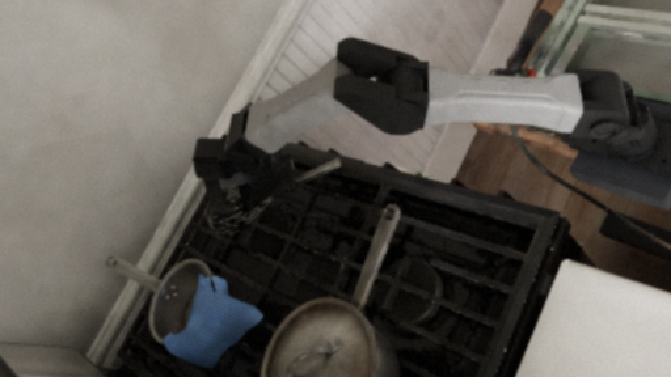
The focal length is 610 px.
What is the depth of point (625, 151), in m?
0.843
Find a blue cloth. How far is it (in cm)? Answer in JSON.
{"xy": [216, 335], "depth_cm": 104.0}
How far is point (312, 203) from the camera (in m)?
1.140
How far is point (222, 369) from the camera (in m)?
1.063
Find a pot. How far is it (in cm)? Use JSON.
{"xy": [376, 246], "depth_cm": 87.1}
